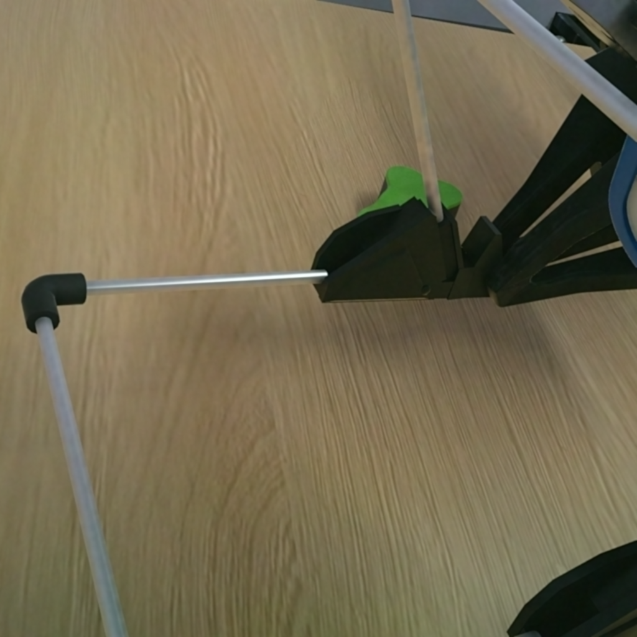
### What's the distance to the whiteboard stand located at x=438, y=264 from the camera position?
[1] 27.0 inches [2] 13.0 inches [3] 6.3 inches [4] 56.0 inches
2

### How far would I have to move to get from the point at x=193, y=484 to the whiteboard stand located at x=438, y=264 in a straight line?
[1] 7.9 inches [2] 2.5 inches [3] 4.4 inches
3

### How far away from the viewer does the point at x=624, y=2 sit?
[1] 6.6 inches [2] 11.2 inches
2

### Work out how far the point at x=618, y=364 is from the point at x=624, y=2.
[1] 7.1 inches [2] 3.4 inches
1

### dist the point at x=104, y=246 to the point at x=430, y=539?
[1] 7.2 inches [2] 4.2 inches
1

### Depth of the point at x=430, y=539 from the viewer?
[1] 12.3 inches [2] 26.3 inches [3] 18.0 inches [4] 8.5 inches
1

